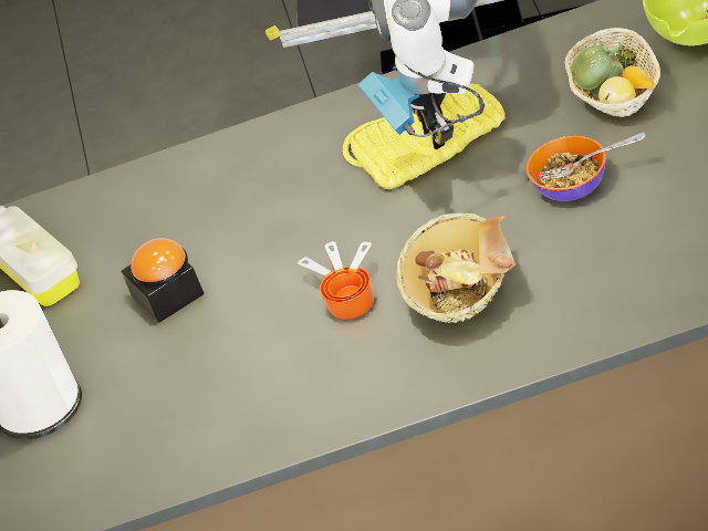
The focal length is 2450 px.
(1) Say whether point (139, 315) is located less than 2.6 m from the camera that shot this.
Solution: No
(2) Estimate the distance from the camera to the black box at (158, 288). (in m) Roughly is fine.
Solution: Around 4.4 m
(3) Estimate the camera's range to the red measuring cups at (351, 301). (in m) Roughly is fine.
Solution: Around 4.3 m
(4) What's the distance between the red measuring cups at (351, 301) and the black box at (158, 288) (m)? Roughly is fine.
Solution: Around 0.4 m
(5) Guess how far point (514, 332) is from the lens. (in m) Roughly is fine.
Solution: Around 4.2 m
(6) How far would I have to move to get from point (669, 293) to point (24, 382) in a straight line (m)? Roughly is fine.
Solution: Around 1.1 m
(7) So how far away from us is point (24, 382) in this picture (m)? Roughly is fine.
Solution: Around 4.2 m
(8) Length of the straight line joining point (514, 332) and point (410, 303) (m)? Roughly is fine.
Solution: Around 0.2 m
